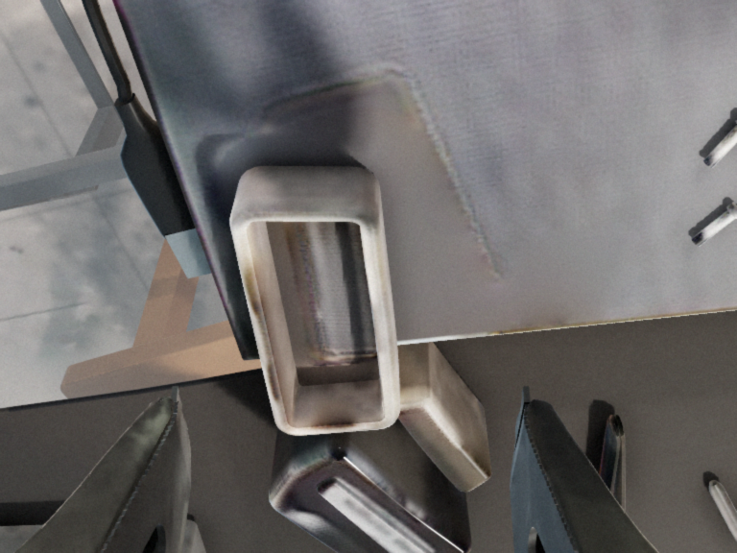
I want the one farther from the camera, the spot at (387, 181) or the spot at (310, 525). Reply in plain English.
The spot at (310, 525) is the more distant one.

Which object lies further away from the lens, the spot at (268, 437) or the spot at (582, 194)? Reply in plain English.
The spot at (268, 437) sits farther back.

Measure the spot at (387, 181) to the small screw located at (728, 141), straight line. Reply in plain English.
I get 6.2 cm.

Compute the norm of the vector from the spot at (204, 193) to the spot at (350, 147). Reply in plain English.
It comes to 3.0 cm.

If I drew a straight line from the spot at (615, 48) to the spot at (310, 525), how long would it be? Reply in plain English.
Somewhere around 14.1 cm.

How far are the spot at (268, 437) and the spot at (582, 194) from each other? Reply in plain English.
roughly 12.8 cm

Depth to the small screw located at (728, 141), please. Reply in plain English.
The camera is 15.7 cm from the small screw located at (728, 141).

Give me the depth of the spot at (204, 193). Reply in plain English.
16.9 cm, roughly.

